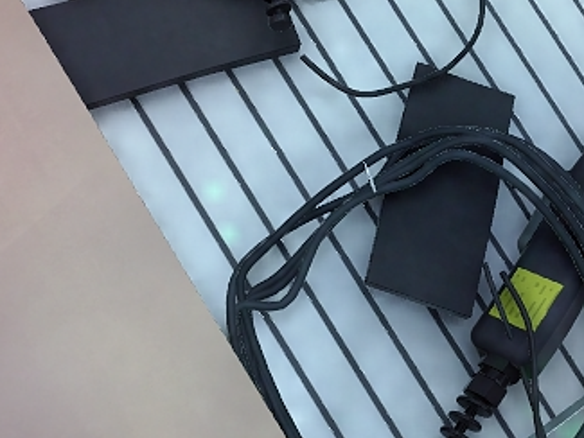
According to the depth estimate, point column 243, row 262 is four hundred sixty millimetres from the camera.
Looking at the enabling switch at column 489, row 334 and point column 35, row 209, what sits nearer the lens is point column 35, row 209.
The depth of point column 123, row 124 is four hundred eighty-eight millimetres.
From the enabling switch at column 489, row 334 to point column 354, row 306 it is eighty-two millimetres.
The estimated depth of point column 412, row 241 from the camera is four hundred seventy-two millimetres.
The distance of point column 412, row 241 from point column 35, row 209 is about two hundred thirty millimetres.
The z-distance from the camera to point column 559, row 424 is four hundred sixty-three millimetres.
